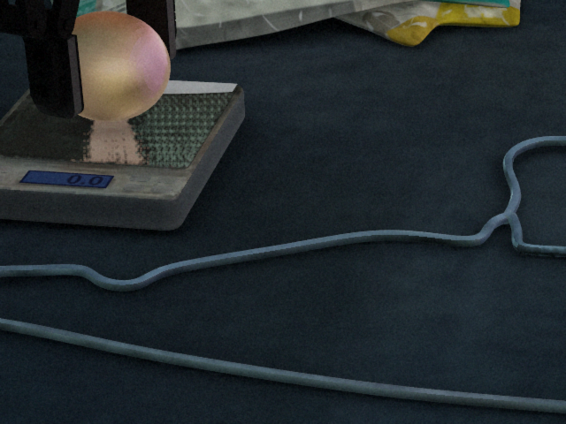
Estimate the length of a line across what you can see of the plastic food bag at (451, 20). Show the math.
Real span ~ 8.5 cm
Opposite edges: (362, 28), (519, 15)
Apparent span = sqrt((519 - 362)**2 + (28 - 15)**2) = 158 px
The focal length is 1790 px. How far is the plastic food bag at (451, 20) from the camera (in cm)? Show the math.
Depth = focal length * real span / apparent span = 1790 * 8.5 / 158 = 96.3 cm
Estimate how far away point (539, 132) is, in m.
0.825
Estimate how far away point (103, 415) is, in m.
0.624
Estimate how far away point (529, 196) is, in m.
0.765
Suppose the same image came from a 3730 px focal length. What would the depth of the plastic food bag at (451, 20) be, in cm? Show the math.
Depth = focal length * real span / apparent span = 3730 * 8.5 / 158 = 200.7 cm
